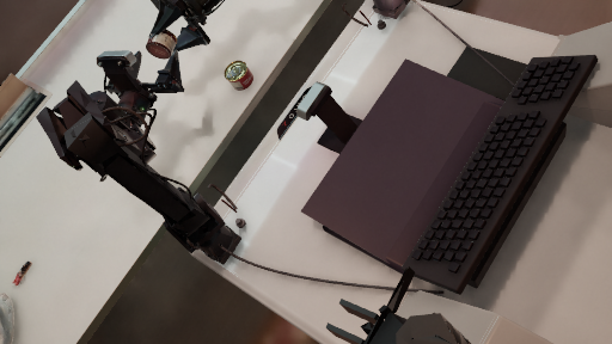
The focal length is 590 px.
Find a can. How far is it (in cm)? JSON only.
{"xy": [159, 47], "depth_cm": 117.1}
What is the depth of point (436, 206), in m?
0.982
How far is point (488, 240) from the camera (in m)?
0.845
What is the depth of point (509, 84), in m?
1.067
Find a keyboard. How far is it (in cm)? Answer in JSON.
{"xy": [491, 166], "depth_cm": 91.7}
